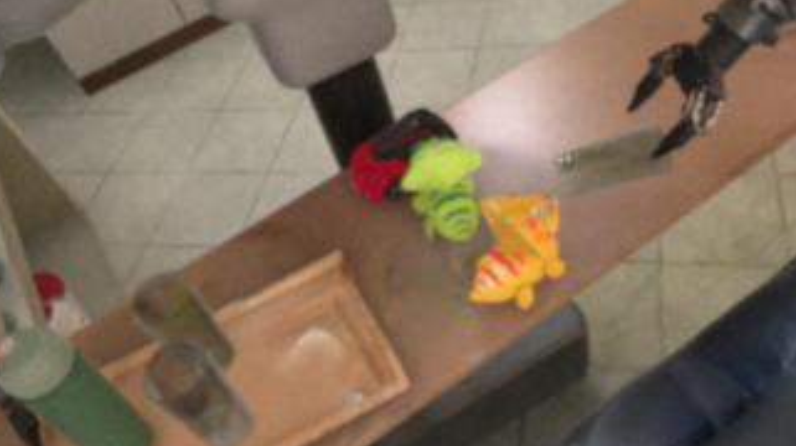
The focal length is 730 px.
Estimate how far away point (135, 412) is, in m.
0.81
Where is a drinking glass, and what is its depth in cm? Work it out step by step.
Location: (571, 174)
Edge pixels: (605, 138), (621, 185)
Size in pixels = sqrt((621 - 605)**2 + (185 - 138)**2) = 50 px
True size ~ 6.5 cm
Depth = focal length * true size / size in pixels = 730 * 6.5 / 50 = 94.9 cm
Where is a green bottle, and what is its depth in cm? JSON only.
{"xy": [85, 427], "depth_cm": 75.0}
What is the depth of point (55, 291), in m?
1.95
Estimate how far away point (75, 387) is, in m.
0.72
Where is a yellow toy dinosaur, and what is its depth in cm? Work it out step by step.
Location: (524, 229)
Edge pixels: (515, 296), (528, 196)
Size in pixels = sqrt((528 - 515)**2 + (296 - 196)**2) = 101 px
True size ~ 12.0 cm
Depth = focal length * true size / size in pixels = 730 * 12.0 / 101 = 86.7 cm
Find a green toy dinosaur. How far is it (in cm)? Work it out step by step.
Location: (452, 214)
Edge pixels: (442, 136), (442, 235)
Size in pixels = 235 - 136 = 99 px
True size ~ 12.6 cm
Depth = focal length * true size / size in pixels = 730 * 12.6 / 99 = 92.9 cm
